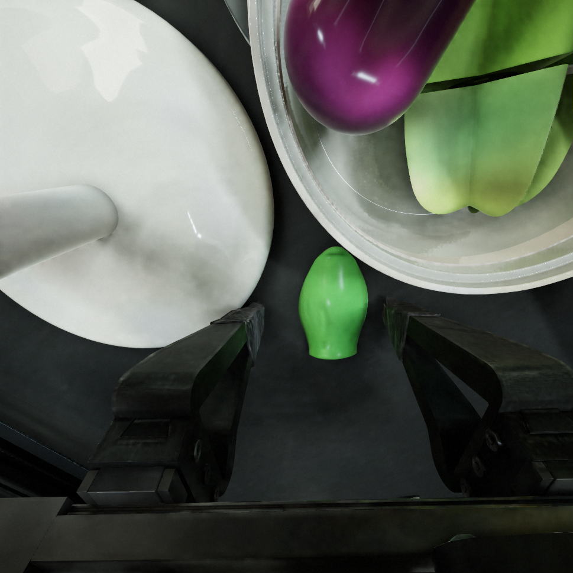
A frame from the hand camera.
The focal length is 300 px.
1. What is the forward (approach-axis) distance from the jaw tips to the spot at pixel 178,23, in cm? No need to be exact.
The spot at pixel 178,23 is 2 cm ahead.
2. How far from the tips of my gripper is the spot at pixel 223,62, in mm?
The fingertips are 106 mm from the spot at pixel 223,62.
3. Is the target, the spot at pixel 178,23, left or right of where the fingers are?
Should be left.
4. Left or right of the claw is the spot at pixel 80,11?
That's left.
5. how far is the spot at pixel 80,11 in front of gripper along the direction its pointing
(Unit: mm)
Looks like 6 mm.
